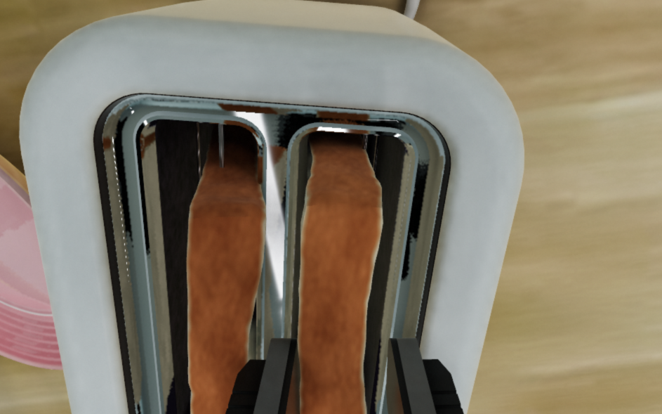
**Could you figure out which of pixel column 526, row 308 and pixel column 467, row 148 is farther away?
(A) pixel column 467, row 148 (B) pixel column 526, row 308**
(B)

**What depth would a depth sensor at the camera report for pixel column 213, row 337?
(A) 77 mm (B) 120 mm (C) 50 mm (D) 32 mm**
(B)

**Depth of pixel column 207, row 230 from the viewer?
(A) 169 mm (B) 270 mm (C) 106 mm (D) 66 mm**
(C)

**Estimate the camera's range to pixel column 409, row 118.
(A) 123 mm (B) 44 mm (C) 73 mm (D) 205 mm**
(A)

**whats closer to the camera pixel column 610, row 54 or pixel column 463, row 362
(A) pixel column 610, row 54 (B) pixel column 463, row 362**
(B)

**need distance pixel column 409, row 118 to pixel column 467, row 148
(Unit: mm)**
17 mm

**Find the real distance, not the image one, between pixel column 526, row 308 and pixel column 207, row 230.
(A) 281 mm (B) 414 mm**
(A)

